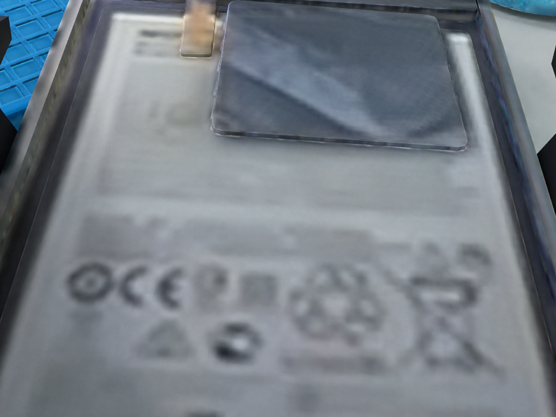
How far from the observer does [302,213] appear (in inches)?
3.29

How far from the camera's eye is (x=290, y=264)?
0.257 feet

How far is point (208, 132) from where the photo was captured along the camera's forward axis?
0.09 m

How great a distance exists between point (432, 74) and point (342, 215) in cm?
3.1

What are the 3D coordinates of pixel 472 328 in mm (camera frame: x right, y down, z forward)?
(22, 14, 74)

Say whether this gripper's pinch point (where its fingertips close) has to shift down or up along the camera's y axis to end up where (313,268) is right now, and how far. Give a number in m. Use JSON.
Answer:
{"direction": "down", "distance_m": 0.027}

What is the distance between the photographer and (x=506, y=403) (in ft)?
0.23

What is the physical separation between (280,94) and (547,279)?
44mm

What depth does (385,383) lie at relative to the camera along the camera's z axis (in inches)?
2.74

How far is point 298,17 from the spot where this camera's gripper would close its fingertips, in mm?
13

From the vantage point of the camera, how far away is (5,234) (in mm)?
81

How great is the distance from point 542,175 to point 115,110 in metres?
0.06

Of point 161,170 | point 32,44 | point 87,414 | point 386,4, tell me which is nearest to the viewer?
point 87,414

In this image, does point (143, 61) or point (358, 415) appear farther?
point (143, 61)

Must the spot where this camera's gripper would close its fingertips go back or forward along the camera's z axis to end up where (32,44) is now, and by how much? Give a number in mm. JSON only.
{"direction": "forward", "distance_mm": 81}

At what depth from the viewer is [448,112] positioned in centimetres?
9.5

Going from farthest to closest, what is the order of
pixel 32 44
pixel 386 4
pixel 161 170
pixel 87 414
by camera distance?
pixel 32 44
pixel 386 4
pixel 161 170
pixel 87 414

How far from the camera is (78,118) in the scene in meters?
0.09

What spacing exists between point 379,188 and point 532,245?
0.02 metres

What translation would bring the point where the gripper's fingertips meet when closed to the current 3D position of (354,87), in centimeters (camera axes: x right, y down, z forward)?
(1.1, 0.2, -0.5)

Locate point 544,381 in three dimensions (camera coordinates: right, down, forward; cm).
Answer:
(2.9, 1.9, 7.0)

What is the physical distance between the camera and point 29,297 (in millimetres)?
74

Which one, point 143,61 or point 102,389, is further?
point 143,61

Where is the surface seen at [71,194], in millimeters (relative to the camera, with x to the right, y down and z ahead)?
(-26, -2, 84)
